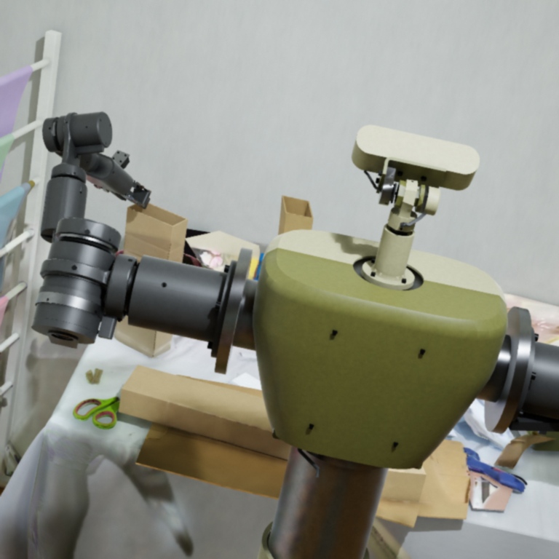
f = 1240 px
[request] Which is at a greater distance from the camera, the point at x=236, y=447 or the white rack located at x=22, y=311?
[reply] the white rack located at x=22, y=311
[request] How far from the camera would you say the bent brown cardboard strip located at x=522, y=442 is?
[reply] 240 centimeters
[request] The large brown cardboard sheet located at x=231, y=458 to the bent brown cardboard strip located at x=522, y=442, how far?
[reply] 60 centimeters
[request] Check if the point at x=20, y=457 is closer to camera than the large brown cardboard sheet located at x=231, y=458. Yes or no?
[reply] no
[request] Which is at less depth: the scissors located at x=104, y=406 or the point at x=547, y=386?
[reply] the point at x=547, y=386
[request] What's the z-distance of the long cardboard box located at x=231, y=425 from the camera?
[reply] 219 centimeters
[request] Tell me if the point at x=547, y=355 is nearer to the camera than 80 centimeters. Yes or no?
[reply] no
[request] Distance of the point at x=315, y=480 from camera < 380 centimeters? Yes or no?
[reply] yes
